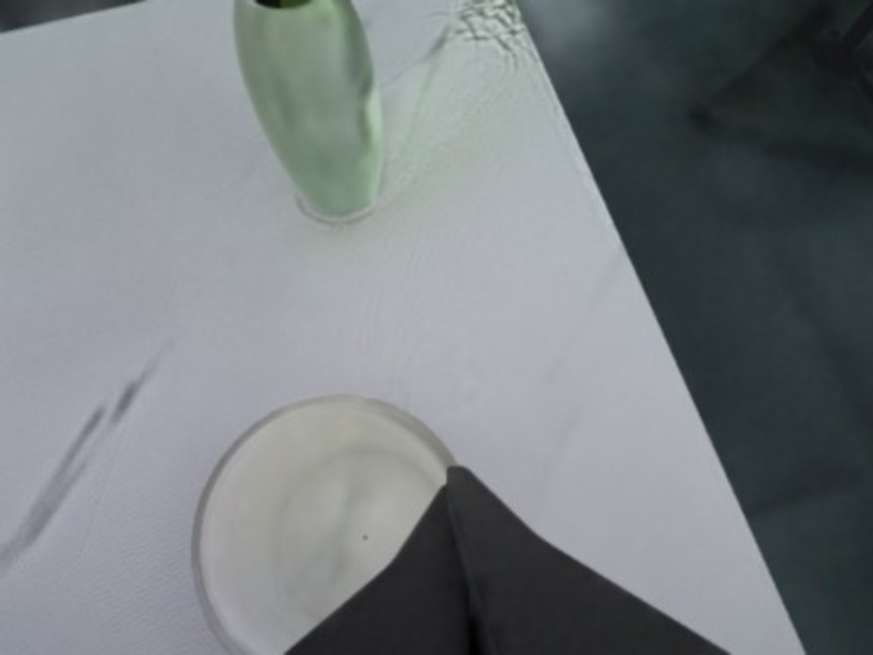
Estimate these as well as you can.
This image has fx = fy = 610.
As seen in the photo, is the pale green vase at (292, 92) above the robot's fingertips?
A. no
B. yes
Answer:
B.
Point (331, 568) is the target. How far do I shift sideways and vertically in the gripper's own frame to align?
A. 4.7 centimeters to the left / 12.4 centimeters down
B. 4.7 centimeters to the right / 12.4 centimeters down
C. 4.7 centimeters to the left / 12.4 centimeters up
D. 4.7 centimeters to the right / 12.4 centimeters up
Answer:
A.
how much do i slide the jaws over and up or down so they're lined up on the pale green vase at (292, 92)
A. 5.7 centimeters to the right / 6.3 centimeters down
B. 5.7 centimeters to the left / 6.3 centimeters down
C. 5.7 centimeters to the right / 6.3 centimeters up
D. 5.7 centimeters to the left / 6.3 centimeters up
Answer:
D.
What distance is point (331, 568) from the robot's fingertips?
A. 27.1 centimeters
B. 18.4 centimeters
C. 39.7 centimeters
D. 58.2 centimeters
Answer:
B.
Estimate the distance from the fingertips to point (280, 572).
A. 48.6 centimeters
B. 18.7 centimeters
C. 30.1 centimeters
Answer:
B.
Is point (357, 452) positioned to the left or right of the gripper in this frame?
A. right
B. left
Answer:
B.
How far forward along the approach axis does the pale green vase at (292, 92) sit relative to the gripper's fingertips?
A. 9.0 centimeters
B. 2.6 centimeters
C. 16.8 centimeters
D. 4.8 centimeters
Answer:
C.
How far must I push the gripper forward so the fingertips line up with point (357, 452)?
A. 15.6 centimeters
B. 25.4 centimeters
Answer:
A.
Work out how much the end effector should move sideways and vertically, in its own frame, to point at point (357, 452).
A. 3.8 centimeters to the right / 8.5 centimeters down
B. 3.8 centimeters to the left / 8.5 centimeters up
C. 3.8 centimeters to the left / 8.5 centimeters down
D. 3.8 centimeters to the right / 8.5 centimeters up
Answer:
C.
